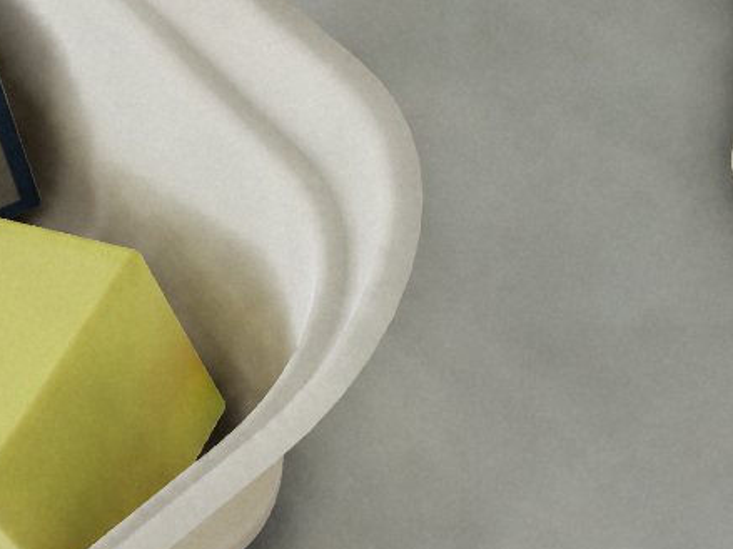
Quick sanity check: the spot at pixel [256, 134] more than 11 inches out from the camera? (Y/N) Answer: N
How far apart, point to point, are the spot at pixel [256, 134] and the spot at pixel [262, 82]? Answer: Looks like 0.2 inches.
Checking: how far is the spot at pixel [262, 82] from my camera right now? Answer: Close to 5.2 inches.
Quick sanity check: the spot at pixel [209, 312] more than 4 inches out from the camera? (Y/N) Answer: Y
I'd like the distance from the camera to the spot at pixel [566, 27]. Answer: The depth is 7.6 inches.
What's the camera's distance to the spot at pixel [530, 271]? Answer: The depth is 6.6 inches.
